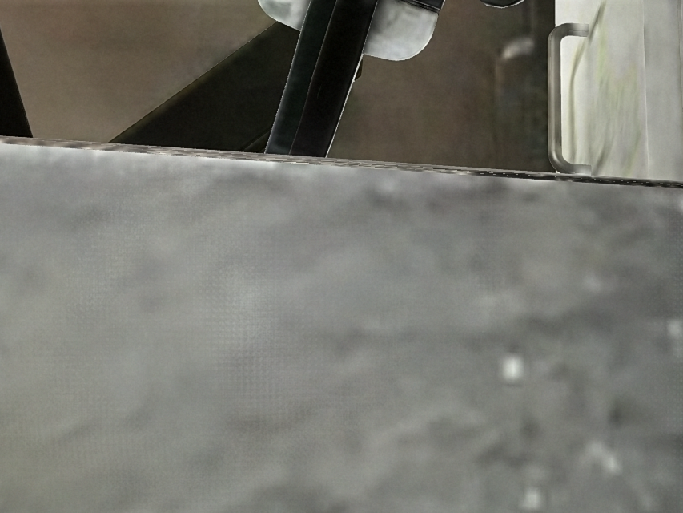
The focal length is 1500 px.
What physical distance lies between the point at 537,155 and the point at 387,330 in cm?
100.9

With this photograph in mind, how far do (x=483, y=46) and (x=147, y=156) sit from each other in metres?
1.05

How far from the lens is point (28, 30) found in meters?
1.22

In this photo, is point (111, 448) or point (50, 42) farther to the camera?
point (50, 42)

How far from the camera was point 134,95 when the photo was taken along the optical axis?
1197 millimetres

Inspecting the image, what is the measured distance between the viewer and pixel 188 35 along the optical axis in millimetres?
1222

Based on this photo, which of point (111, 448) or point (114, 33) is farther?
point (114, 33)

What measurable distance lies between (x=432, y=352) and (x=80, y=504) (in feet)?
0.16

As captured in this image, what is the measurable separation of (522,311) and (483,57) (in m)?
1.04

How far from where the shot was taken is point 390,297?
0.665 ft

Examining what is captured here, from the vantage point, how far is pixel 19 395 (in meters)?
0.19

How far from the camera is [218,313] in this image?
0.658ft

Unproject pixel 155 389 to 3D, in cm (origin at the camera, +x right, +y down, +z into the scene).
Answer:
(-2.4, 1.7, 19.6)

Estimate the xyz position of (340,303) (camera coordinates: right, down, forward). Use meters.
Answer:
(0.000, 0.006, 0.202)

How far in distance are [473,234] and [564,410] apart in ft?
0.09

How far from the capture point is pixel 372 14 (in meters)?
0.28

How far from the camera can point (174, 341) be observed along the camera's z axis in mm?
198

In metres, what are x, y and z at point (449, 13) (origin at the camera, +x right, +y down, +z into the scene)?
(0.089, -0.201, 1.244)

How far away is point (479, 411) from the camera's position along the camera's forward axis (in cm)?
19.7

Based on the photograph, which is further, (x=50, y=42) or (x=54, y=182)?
(x=50, y=42)

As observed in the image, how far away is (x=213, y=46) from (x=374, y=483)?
1052 mm
